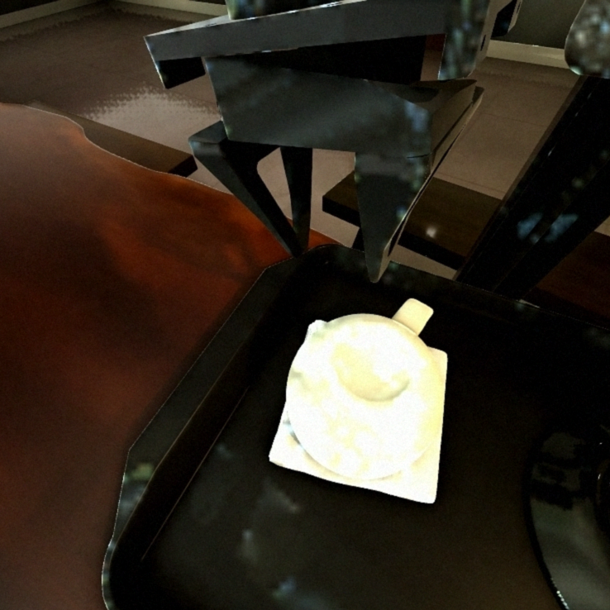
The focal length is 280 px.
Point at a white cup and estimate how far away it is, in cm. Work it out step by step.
Position in the image: (351, 371)
Opposite edges: (353, 314), (376, 478)
Apparent size = sqrt((376 - 353)^2 + (478 - 314)^2) = 166 px
Physical size: about 9.3 cm
Depth = focal length * physical size / apparent size = 280 * 9.3 / 166 = 15.7 cm
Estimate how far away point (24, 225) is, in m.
0.353
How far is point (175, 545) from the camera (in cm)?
17.2
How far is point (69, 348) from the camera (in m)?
0.255
